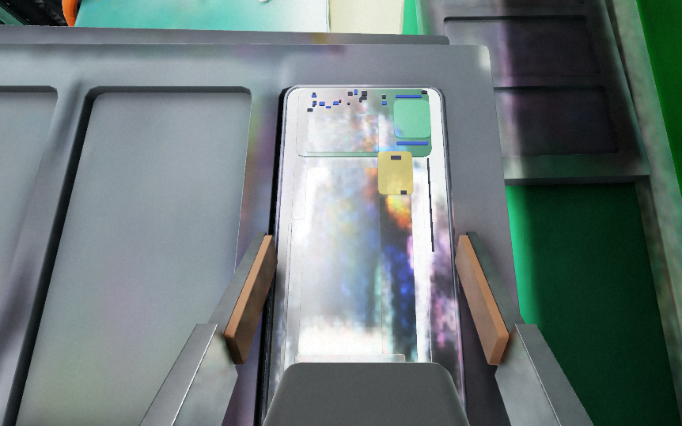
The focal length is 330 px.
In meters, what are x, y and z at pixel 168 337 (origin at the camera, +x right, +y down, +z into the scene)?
(-0.073, 0.053, 0.149)

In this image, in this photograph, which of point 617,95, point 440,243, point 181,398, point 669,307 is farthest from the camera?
point 617,95

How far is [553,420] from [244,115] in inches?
6.60

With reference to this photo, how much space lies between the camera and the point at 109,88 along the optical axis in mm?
174

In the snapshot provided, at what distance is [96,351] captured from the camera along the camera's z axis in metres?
0.15

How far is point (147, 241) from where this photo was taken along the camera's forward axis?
159mm

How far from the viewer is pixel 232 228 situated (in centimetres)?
15.7

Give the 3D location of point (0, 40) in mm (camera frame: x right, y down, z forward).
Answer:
(-208, -107, 214)

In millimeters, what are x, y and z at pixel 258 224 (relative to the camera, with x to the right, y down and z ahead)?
(-37, 5, 151)

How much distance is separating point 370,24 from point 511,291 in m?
0.23

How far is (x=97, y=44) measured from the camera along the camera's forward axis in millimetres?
179

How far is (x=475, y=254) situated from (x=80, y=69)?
0.21m

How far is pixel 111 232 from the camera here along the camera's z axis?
161mm

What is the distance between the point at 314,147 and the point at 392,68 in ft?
0.20

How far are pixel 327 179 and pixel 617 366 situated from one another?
1.163 ft

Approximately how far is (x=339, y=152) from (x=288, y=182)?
0.03m

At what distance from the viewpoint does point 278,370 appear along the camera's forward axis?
13.6 cm

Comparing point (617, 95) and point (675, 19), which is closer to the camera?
point (617, 95)

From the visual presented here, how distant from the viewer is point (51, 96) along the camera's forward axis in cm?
17.9

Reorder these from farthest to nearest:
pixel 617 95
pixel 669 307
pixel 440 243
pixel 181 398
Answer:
pixel 617 95, pixel 669 307, pixel 440 243, pixel 181 398

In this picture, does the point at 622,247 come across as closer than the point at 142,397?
No

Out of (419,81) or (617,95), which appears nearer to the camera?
(419,81)

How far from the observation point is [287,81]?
0.17 metres
